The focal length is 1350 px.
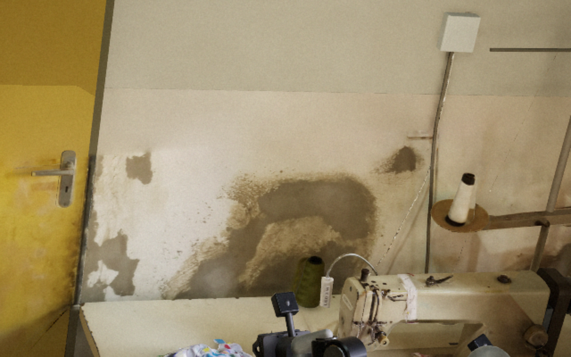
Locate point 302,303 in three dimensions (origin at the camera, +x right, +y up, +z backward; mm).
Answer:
(37, -275, -2986)

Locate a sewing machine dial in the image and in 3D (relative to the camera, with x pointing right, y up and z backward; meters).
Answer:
(533, 342), at (0.516, -0.340, -2.802)

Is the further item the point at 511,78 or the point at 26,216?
the point at 511,78

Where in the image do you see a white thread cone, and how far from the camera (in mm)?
(460, 199), 2926 mm

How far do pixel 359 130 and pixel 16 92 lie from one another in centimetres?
75.7

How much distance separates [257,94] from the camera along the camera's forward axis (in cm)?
280.8

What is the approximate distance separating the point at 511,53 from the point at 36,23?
41.73 inches

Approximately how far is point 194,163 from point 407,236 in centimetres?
57.2

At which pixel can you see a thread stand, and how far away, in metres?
[482, 223], 2.947 metres

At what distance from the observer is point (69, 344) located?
2918 mm

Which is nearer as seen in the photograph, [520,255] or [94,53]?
[94,53]

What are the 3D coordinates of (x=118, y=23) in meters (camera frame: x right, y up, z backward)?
(-0.326, 0.302, -2.630)

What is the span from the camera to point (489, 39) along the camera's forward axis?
116.04 inches

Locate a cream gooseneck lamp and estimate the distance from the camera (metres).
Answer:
(327,293), 2.718 metres

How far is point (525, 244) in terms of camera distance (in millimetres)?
3248

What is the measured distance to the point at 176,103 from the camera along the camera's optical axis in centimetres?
275.3

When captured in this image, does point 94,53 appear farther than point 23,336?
No

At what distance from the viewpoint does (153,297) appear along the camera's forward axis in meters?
2.947

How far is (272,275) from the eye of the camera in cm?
303.0

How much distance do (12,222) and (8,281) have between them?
138mm

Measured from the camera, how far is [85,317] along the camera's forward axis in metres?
2.805
